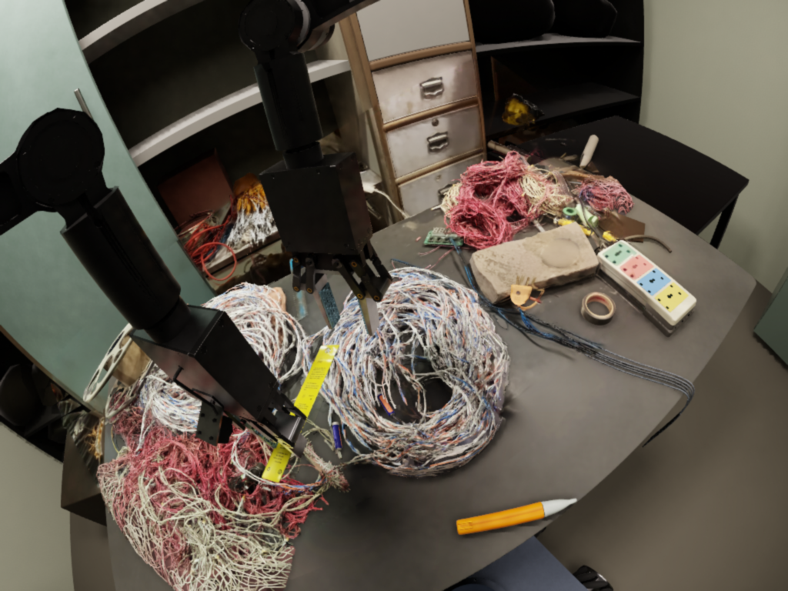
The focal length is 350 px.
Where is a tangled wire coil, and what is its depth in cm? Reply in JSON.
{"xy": [472, 375], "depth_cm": 45.5}
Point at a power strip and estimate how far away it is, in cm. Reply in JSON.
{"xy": [641, 273], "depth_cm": 51.6}
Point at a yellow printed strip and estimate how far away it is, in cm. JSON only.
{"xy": [318, 390], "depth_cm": 40.5}
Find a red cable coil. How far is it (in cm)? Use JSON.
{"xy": [203, 235], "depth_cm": 100.8}
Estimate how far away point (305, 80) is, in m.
0.26
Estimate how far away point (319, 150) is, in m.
0.30
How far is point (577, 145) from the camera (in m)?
1.07
